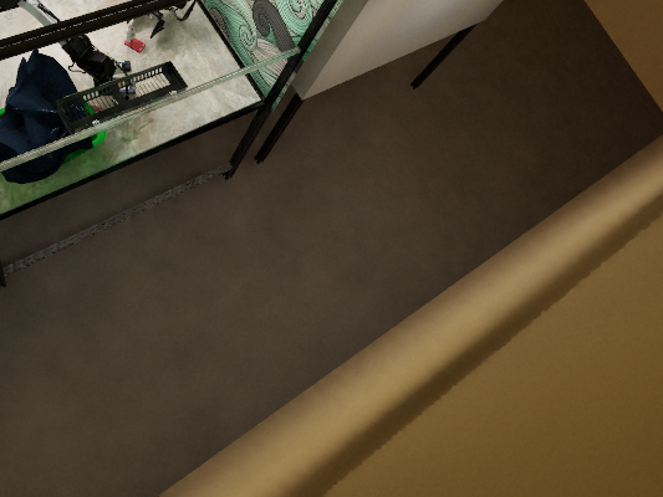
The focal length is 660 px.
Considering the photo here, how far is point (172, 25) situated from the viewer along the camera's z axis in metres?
2.658

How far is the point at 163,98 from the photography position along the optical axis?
2147mm

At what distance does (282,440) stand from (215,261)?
1271 millimetres

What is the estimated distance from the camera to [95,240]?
3024 millimetres

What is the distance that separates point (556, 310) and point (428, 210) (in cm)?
231.6

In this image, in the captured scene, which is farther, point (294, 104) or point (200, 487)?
point (294, 104)

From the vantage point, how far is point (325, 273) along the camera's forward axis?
342.4 cm

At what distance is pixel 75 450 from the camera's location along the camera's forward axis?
8.926 feet

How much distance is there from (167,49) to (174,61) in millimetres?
60

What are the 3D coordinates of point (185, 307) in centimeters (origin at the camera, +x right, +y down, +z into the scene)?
(-68.7, 27.9, 308.8)

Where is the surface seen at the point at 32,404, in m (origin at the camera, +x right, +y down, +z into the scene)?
(-1.241, 0.649, 2.714)

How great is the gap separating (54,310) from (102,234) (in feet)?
1.351

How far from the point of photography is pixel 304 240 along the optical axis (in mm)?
3439

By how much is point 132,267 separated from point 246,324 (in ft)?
1.978

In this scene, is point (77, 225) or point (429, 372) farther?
point (77, 225)

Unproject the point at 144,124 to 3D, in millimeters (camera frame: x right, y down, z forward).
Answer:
(-706, -468, 2475)

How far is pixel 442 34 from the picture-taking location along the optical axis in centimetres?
323.7

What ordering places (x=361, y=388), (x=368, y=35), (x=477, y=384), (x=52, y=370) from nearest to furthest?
(x=477, y=384), (x=361, y=388), (x=368, y=35), (x=52, y=370)

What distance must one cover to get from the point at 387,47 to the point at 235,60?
0.680 metres

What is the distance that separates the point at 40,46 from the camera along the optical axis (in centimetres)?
142.7

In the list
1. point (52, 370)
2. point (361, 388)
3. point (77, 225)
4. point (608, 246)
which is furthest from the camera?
point (77, 225)

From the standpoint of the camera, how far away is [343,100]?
12.560ft
